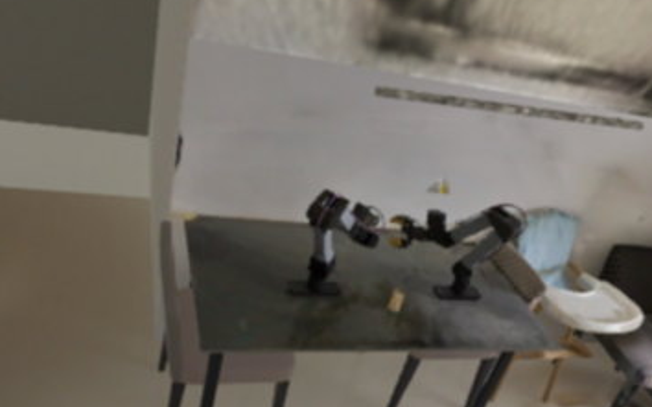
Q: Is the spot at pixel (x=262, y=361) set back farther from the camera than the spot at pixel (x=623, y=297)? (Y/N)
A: N
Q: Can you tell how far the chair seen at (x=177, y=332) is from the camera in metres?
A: About 1.90 m.
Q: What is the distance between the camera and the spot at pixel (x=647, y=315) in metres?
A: Depth: 3.15 m.
